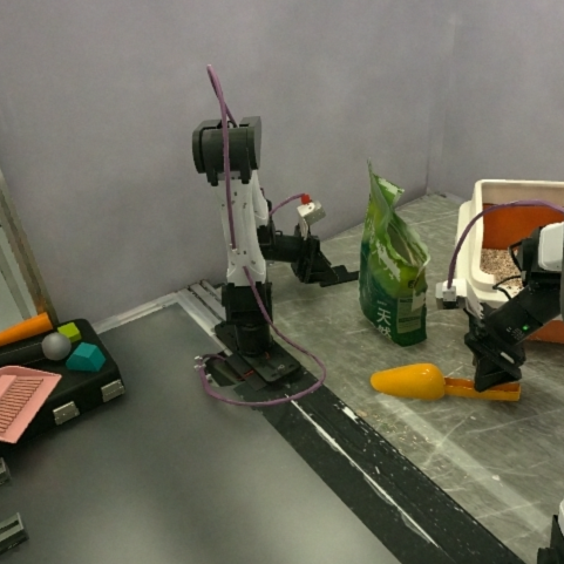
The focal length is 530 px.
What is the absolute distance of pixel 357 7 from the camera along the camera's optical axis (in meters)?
1.129

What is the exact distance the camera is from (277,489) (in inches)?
29.38

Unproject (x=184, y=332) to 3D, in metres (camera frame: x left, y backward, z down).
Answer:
(0.195, -1.063, 0.101)

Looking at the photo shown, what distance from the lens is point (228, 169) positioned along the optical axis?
2.391 feet

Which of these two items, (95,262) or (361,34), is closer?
(95,262)

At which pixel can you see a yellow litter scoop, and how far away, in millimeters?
[428, 382], 852 millimeters

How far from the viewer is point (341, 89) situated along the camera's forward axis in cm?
120.6

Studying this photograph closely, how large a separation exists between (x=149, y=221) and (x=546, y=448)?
31.89 inches

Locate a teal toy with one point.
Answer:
(88, 353)

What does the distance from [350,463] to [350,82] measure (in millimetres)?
841

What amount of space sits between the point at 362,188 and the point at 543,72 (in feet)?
1.563

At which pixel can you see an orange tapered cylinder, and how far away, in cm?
(25, 327), 96.4 cm

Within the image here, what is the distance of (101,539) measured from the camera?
70.3cm

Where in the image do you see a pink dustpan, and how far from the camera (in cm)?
[26,416], 81.1 cm

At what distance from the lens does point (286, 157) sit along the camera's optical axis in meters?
1.206

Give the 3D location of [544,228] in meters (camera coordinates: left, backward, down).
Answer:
(-0.326, -0.664, -0.067)

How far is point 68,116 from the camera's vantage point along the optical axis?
0.906 m

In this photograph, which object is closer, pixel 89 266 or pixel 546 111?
pixel 89 266

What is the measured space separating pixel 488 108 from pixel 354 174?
361mm

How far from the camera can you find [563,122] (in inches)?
46.20

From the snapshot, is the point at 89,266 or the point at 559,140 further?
the point at 559,140
